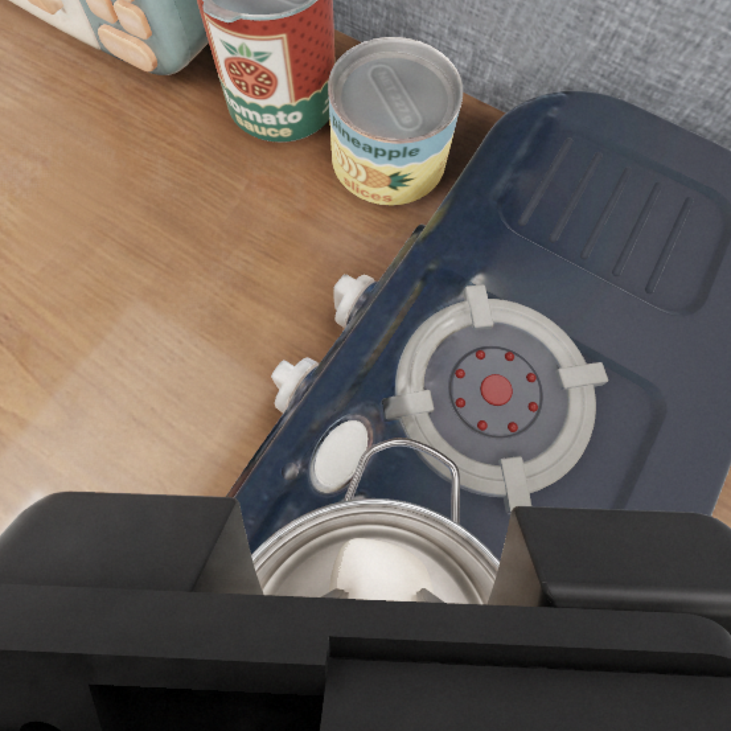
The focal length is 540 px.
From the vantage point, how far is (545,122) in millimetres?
262

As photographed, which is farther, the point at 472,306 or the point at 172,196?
the point at 172,196

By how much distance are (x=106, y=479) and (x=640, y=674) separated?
25.6cm

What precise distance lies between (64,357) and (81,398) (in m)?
0.024

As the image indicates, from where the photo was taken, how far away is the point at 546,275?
23.7 centimetres

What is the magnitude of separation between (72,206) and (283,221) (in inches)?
4.54

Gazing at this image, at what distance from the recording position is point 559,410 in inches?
8.65

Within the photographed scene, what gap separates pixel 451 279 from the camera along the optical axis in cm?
23.8

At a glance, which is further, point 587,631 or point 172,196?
point 172,196

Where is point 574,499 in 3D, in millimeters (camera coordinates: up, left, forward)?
(-51, -81, 214)

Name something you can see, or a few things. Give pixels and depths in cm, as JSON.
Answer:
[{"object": "tomato sauce can", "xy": [257, 76], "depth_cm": 26.0}]

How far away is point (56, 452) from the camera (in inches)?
10.05

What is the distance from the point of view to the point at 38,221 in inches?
11.39

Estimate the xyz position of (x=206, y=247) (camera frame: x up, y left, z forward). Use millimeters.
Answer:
(64, 85, 287)

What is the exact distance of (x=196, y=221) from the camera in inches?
11.48

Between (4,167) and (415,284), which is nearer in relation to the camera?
(415,284)

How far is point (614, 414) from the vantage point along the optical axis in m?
0.224

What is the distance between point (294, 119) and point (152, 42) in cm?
8.8
